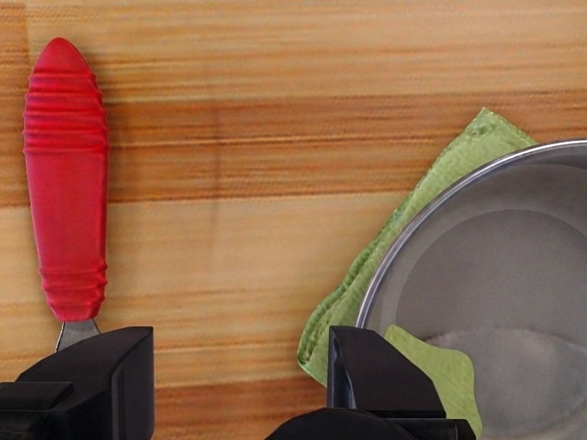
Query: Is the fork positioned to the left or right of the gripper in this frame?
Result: left
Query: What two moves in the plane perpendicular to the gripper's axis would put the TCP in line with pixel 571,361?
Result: right 10.1 centimetres; down 2.2 centimetres
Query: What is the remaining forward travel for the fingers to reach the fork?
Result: 5.2 centimetres
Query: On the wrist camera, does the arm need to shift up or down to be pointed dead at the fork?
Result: up
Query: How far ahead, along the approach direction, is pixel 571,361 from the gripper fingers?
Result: 7.2 centimetres
